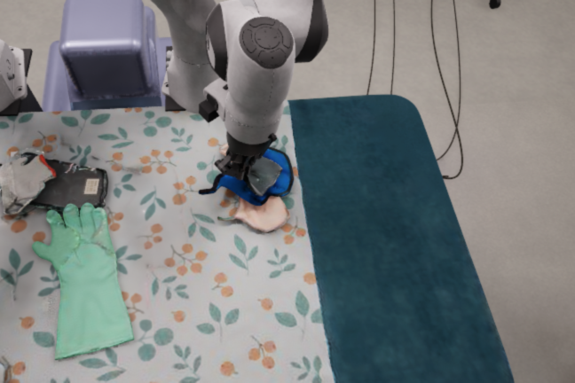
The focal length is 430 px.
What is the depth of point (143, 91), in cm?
119.5
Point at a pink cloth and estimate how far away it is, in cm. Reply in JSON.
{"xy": [256, 217], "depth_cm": 87.3}
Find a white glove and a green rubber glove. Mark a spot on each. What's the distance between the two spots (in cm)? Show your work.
White glove: at (17, 177), depth ≈ 87.3 cm
Green rubber glove: at (86, 242), depth ≈ 83.4 cm
Gap in the image plane ≈ 20.0 cm
Depth gap = 87.3 - 83.4 = 3.9 cm
Total distance = sqrt(gap in the image plane^2 + depth gap^2) = sqrt(20.0^2 + 3.9^2) = 20.4 cm
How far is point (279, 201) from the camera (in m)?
0.89
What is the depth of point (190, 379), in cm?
73.4
